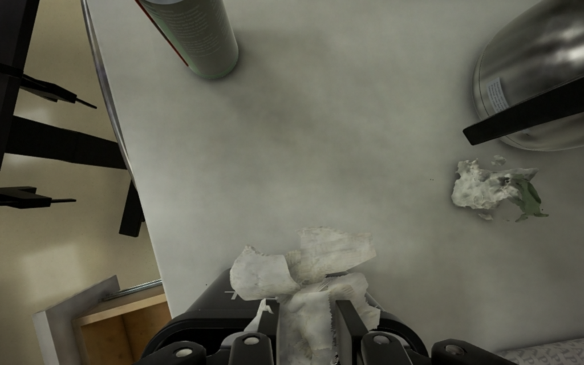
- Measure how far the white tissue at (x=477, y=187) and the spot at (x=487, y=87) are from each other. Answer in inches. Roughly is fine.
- 5 inches.
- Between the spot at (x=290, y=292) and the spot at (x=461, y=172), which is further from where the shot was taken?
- The spot at (x=461, y=172).
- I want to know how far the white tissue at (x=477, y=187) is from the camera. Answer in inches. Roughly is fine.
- 12 inches.
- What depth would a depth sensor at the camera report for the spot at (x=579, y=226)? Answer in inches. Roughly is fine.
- 14 inches.
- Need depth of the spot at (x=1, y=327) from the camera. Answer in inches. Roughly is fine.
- 46 inches.
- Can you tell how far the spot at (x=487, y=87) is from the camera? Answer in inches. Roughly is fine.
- 12 inches.
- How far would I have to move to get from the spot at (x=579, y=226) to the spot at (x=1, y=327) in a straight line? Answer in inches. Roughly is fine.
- 74 inches.
